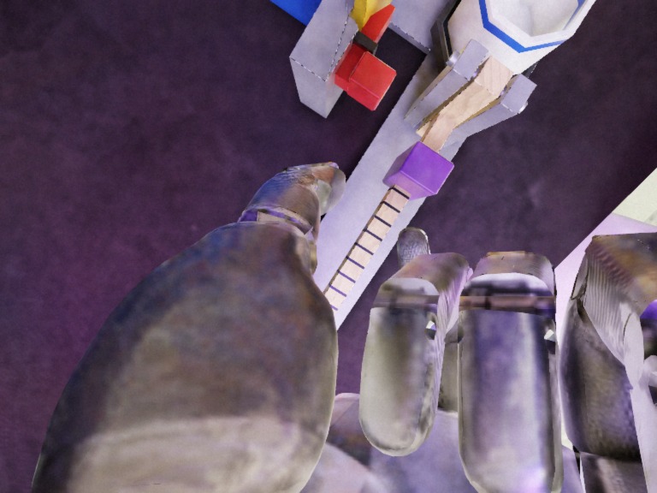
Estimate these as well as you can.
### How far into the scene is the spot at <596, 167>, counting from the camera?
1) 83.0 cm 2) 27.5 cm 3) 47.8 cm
2

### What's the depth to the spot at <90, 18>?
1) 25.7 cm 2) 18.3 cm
1

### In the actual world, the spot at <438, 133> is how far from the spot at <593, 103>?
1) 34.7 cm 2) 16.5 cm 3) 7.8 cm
2

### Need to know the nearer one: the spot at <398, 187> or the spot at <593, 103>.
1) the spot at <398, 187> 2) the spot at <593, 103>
1

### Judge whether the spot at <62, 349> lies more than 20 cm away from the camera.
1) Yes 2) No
1

